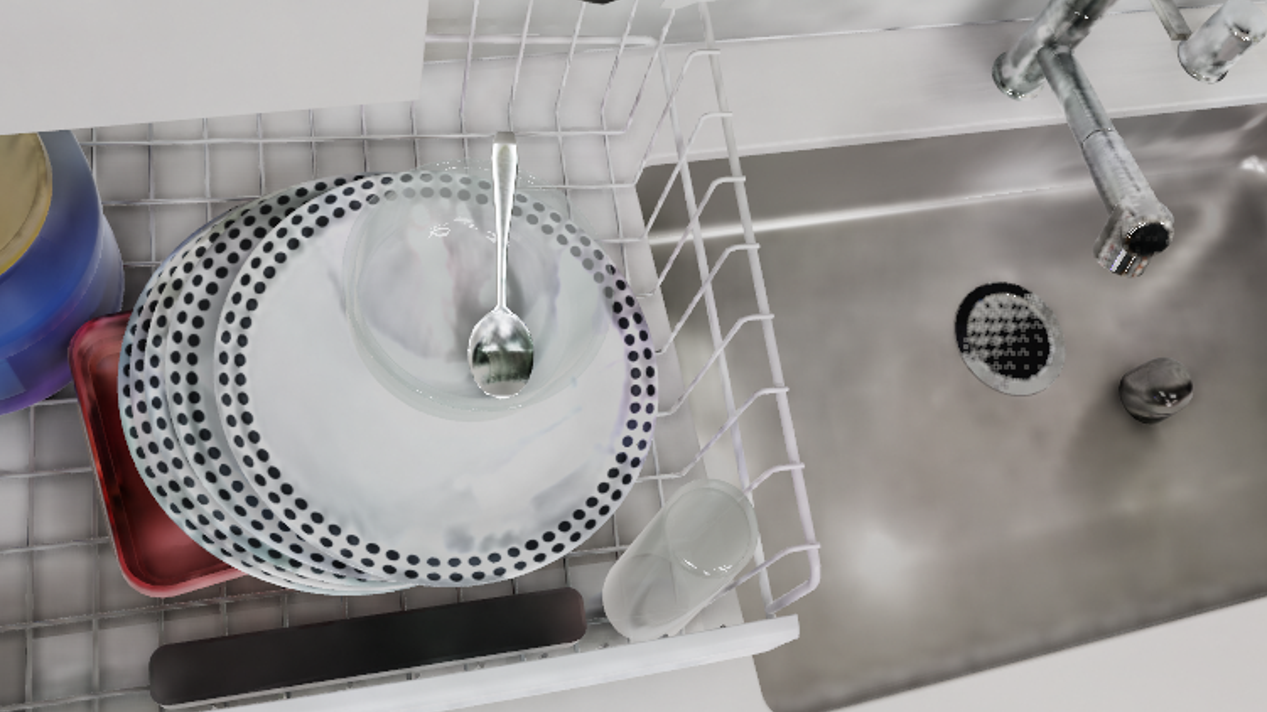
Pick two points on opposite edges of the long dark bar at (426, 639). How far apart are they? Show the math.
Physical size ≈ 24.9 cm
Edge pixels: (148, 679), (585, 617)
Size in the image = √((585 - 148)² + (679 - 617)²) = 441 px
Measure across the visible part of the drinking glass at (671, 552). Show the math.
Physical size ≈ 5.4 cm
Edge pixels: (646, 527), (714, 595)
Size in the image = √((714 - 646)² + (595 - 527)²) = 96 px
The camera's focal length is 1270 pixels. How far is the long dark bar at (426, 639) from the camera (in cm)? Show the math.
Distance from the camera = focal length × physical size / size in the image = 1270 × 24.9 / 441 = 71.7 cm
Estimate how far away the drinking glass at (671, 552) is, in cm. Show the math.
Distance from the camera = focal length × physical size / size in the image = 1270 × 5.4 / 96 = 71.4 cm
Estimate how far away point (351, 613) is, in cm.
79.0
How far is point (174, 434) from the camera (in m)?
0.71
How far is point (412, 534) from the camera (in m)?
0.72
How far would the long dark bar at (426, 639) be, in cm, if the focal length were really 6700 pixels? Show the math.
Distance from the camera = focal length × physical size / size in the image = 6700 × 24.9 / 441 = 378.3 cm
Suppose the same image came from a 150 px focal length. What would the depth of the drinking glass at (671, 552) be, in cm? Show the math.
Distance from the camera = focal length × physical size / size in the image = 150 × 5.4 / 96 = 8.4 cm
